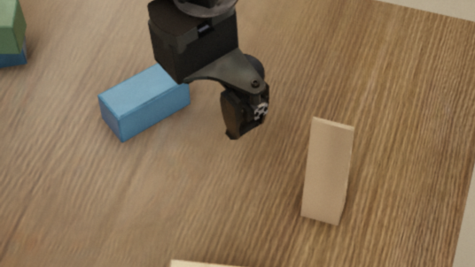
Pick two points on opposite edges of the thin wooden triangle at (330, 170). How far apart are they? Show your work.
Actual size ≈ 2.9 cm
Opposite edges: (305, 168), (349, 173)
Apparent size = √((349 - 305)² + (173 - 168)²) = 44 px
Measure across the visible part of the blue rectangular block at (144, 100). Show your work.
Actual size ≈ 4.0 cm
Opposite edges: (131, 76), (157, 122)
Apparent size = √((157 - 131)² + (122 - 76)²) = 53 px
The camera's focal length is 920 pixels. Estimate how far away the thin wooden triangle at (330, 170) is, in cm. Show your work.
Distance = focal length · actual size / apparent size = 920 · 2.9 / 44 = 60.6 cm
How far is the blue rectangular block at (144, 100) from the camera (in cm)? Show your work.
Distance = focal length · actual size / apparent size = 920 · 4.0 / 53 = 69.4 cm
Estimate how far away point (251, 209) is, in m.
0.645
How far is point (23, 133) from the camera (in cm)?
68.4
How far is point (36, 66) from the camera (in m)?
0.723
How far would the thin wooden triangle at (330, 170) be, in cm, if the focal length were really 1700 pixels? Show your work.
Distance = focal length · actual size / apparent size = 1700 · 2.9 / 44 = 112.0 cm
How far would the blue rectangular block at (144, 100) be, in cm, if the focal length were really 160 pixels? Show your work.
Distance = focal length · actual size / apparent size = 160 · 4.0 / 53 = 12.1 cm
